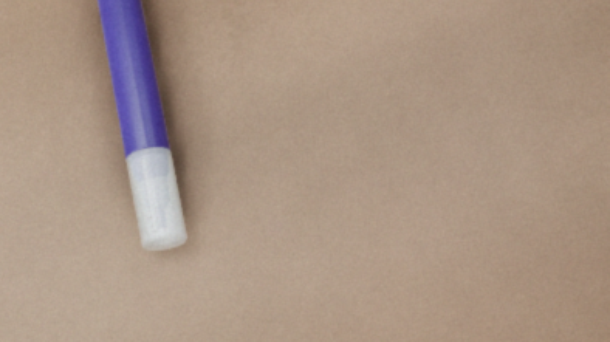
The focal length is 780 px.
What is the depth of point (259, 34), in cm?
29.3
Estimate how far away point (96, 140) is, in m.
0.298
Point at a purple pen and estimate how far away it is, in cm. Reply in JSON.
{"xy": [149, 112], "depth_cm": 27.9}
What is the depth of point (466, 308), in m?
0.251
